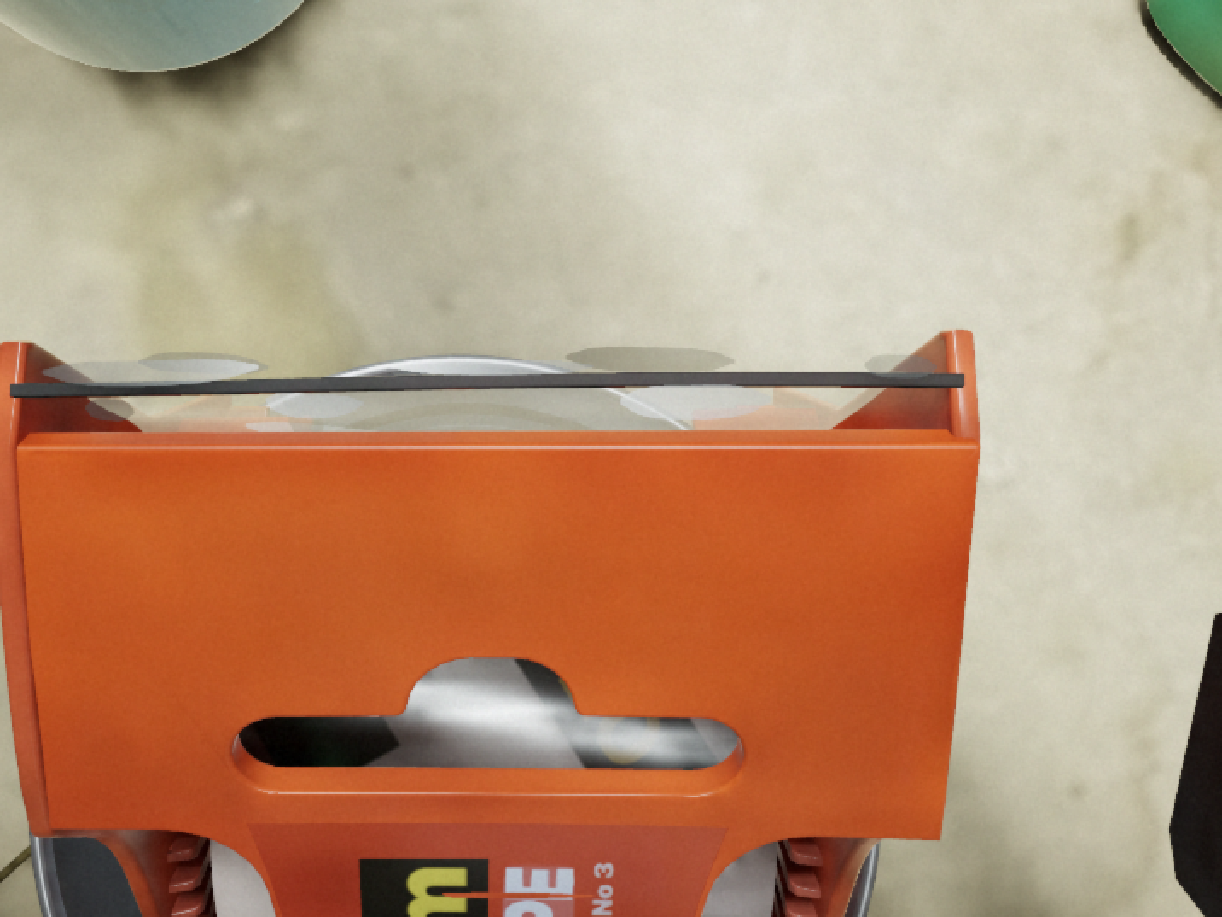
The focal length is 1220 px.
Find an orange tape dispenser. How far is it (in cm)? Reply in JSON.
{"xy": [490, 716], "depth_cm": 10.6}
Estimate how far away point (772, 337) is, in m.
0.163
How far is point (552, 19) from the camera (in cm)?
16.9
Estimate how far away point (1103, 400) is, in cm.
16.2
